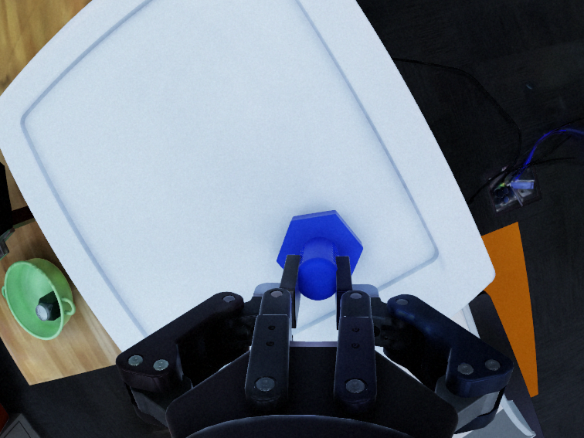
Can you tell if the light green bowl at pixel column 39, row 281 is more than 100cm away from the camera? No.
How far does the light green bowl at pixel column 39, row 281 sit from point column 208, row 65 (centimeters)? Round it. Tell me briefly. ~63cm
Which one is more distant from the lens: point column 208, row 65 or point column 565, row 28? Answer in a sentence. Point column 565, row 28 sits farther back.
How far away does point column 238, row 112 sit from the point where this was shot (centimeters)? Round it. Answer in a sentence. Its depth is about 22cm.
